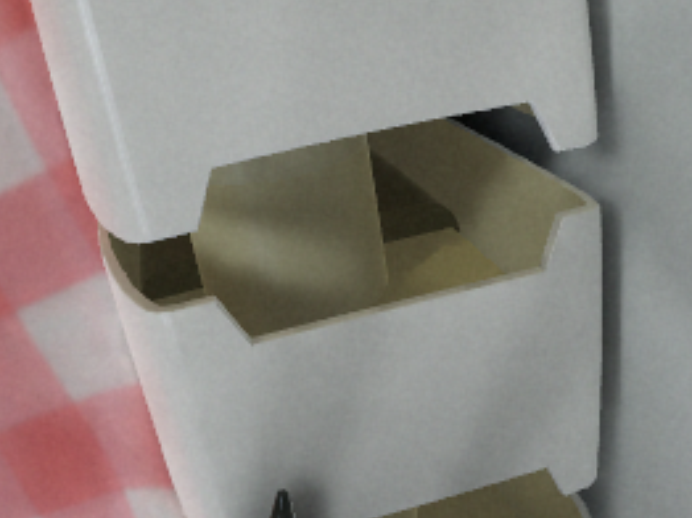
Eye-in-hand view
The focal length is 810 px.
depth reading for the spot at pixel (487, 305)	13 centimetres
closer to camera (the spot at pixel (423, 239) vs the spot at pixel (550, 154))	the spot at pixel (550, 154)
the spot at pixel (173, 1)-the spot at pixel (402, 281) closer to camera	the spot at pixel (173, 1)
the spot at pixel (241, 101) distance from viewpoint	11 centimetres
the spot at pixel (260, 59) distance from lens	11 centimetres
